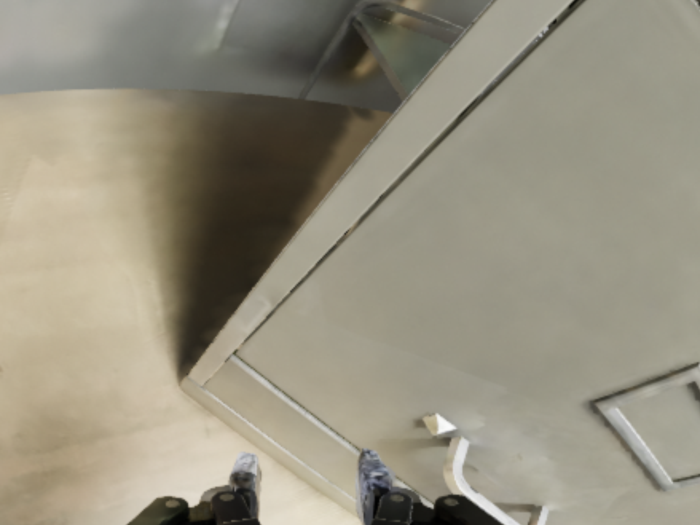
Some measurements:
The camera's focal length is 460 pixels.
Between point <593, 406> and point <131, 195>, the one lying at greater depth is point <131, 195>.
From the lens, point <332, 417> is about 29.8 centimetres away.
The segment joining point <131, 195> and point <566, 501> has a length of 48.6 centimetres.
Point <318, 270> lies at roughly 21.0 centimetres from the camera.
Point <566, 501> is at a depth of 24.1 centimetres.
The estimated depth of point <420, 366> from the camera is 22.2 centimetres.
Along the camera's viewing axis, point <353, 423> is 29.1 centimetres out.
